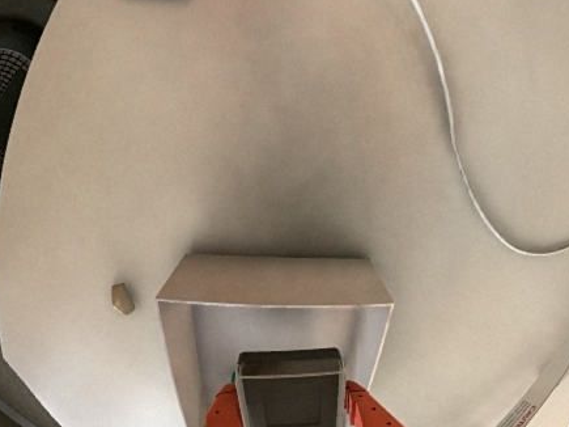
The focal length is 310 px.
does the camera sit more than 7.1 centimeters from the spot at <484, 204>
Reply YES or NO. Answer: YES
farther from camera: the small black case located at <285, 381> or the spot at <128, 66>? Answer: the spot at <128, 66>
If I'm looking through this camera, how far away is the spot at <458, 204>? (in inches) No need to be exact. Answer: about 7 inches
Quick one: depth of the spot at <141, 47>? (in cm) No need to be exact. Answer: about 15 centimeters
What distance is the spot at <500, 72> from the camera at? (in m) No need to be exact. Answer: about 0.14 meters
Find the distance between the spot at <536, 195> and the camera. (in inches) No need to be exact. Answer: about 7 inches
